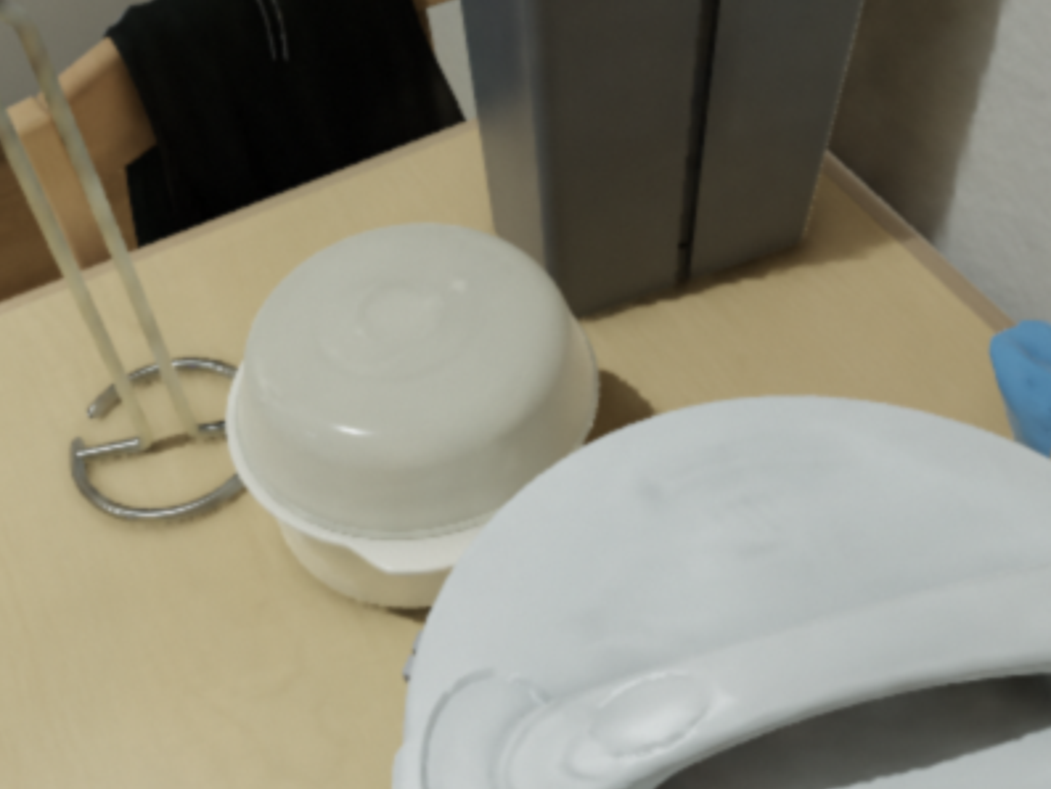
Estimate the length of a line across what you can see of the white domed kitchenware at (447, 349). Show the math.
True size ≈ 18.6 cm
Edge pixels: (267, 493), (545, 272)
Apparent size = sqrt((545 - 267)^2 + (493 - 272)^2) = 355 px
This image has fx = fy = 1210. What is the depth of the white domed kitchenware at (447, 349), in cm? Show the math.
Depth = focal length * true size / apparent size = 1210 * 18.6 / 355 = 63.4 cm
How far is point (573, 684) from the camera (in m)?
0.384
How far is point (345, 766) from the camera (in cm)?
63.8
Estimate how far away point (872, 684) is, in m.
0.333
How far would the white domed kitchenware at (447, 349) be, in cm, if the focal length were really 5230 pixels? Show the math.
Depth = focal length * true size / apparent size = 5230 * 18.6 / 355 = 274.0 cm
